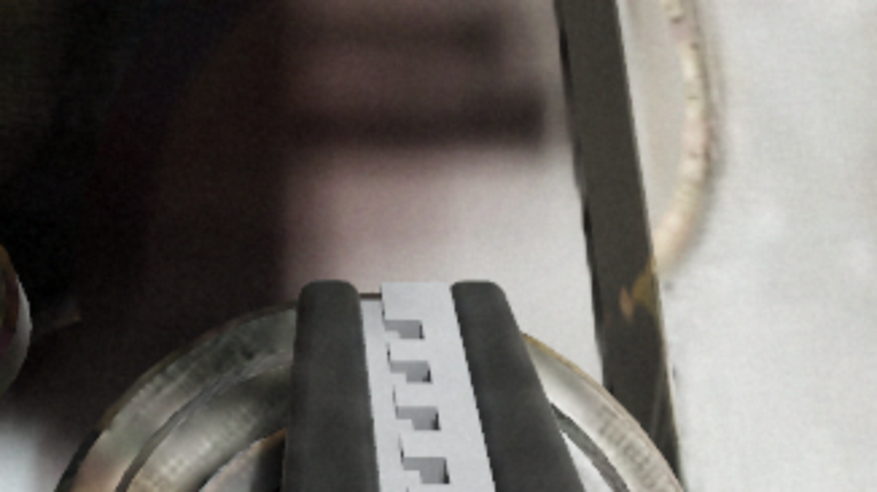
how far is the hand from the spot at pixel (x=44, y=358) at the finger tips
Answer in a sentence. The distance separating the spot at pixel (x=44, y=358) from the fingertips is 45 millimetres.
